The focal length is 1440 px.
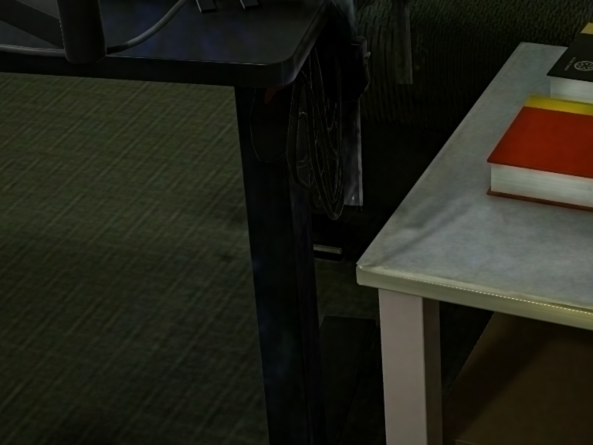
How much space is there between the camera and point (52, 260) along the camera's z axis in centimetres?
231.9

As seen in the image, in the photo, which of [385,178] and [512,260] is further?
[385,178]

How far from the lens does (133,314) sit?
217.4 cm

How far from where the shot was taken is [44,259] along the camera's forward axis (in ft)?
7.62

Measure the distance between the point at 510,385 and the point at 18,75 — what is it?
1582 millimetres

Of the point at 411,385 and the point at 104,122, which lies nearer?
the point at 411,385

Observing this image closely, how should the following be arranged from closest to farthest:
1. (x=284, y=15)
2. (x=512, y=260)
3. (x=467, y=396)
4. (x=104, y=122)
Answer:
1. (x=284, y=15)
2. (x=512, y=260)
3. (x=467, y=396)
4. (x=104, y=122)

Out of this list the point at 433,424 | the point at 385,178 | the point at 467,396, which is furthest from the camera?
the point at 385,178

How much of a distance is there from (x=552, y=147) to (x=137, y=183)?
1.14m

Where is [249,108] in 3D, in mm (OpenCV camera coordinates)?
(-48, -116, 1469)

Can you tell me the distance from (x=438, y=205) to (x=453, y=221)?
1.39 inches

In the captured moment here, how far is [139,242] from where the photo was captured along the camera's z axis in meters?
2.35

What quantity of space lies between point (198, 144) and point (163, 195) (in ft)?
0.61

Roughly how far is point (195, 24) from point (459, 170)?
452 millimetres

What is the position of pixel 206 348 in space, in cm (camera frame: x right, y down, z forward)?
(-13.0, 18.2, 208.5)

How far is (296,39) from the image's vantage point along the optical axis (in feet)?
3.91

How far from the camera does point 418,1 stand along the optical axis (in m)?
2.04

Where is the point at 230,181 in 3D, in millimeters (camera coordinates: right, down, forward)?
(-114, -71, 2500)

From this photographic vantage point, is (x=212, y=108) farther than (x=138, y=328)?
Yes

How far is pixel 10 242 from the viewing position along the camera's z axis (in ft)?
7.79

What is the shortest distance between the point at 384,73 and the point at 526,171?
584 millimetres

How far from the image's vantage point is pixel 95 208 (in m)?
2.45

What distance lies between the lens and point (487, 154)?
1.60 m
